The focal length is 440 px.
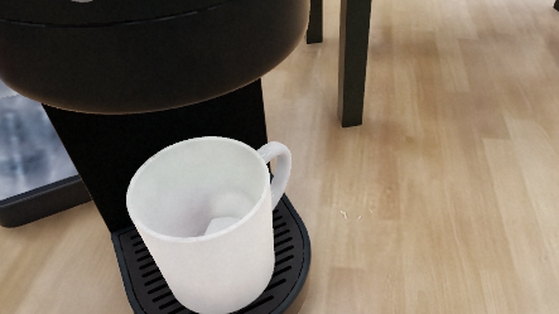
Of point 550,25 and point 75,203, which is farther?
point 550,25

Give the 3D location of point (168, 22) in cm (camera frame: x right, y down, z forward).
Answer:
(-3.0, -3.6, 12.1)

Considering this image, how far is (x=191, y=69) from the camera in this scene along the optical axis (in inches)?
5.23

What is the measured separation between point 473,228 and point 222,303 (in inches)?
7.84

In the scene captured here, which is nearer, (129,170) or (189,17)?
(189,17)

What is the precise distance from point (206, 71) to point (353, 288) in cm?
21.9

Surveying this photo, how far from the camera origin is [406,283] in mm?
304

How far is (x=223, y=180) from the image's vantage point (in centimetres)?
28.1

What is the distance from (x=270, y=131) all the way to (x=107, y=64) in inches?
11.94

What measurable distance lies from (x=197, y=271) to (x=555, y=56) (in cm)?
48.9

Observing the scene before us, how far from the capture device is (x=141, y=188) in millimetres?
246

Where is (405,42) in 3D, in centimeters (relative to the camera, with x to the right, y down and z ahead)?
(15.7, -14.3, 53.3)

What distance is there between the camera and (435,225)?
0.336 meters

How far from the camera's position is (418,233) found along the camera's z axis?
0.332 metres

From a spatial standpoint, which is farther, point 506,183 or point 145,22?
point 506,183

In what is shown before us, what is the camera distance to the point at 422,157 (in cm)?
39.0

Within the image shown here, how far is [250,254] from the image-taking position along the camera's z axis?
0.236 metres
